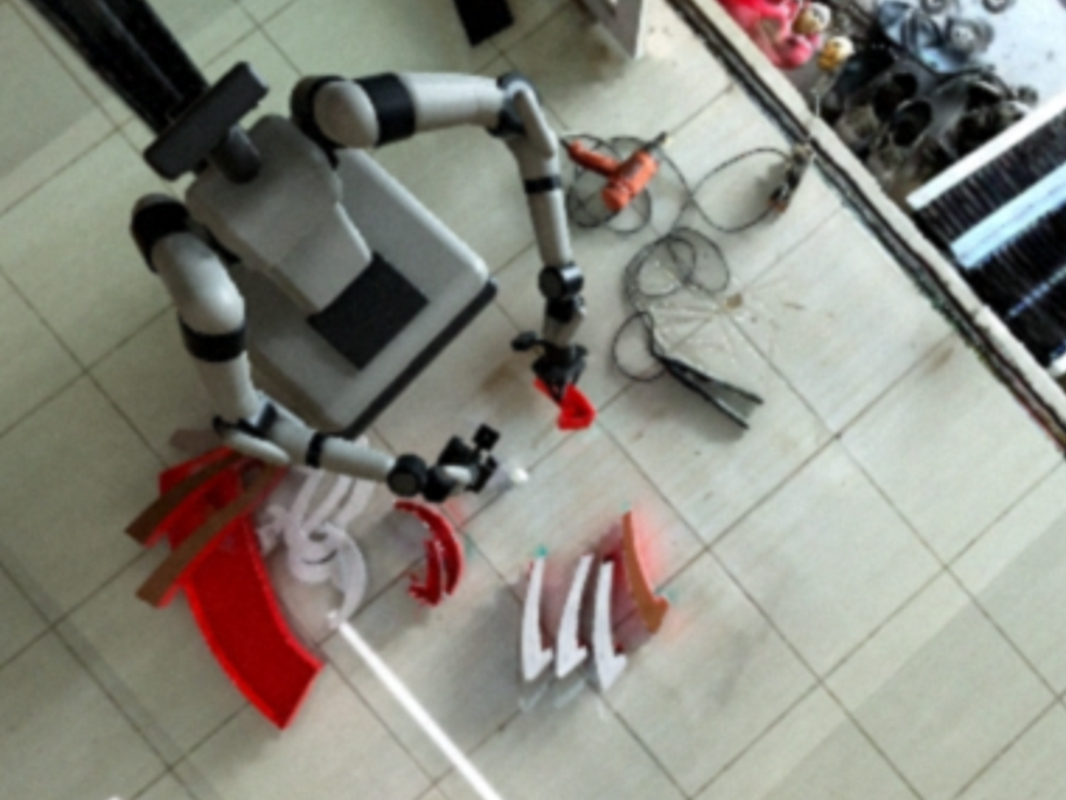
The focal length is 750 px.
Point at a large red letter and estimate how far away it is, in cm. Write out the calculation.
Location: (231, 618)
Endpoints: (210, 648), (280, 615)
Size in pixels = √((280 - 210)² + (648 - 615)²) = 77 px
True size ≈ 16.8 cm
Distance = focal length · true size / size in pixels = 750 · 16.8 / 77 = 163.6 cm
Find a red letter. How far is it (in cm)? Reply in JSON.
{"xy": [147, 526], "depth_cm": 155.2}
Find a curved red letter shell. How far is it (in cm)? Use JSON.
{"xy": [447, 540], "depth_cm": 166.8}
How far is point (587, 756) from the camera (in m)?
1.654
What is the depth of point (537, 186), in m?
1.247
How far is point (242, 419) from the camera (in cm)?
124.2
